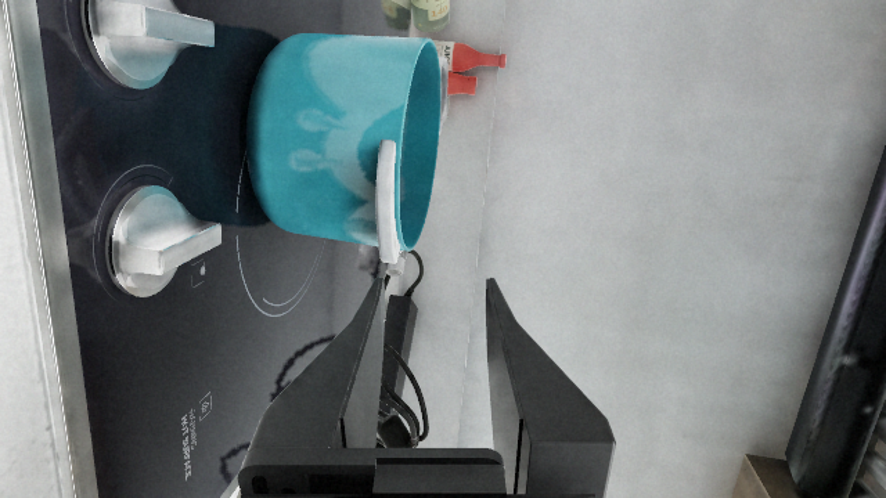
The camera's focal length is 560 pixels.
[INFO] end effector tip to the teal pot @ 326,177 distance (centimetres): 9.3
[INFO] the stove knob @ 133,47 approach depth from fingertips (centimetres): 1.7
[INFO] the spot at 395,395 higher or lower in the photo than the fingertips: lower
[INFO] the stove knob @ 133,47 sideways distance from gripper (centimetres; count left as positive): 9.7
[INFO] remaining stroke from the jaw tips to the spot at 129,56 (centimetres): 1.6
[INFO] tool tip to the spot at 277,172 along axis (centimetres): 7.9
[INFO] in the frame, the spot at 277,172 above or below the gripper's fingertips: above
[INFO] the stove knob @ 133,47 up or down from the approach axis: up
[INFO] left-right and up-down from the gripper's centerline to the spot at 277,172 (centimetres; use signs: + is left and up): 7.6, 1.7
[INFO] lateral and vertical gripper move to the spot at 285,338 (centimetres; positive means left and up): 9.9, -10.9
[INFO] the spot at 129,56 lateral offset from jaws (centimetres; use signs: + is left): 9.9
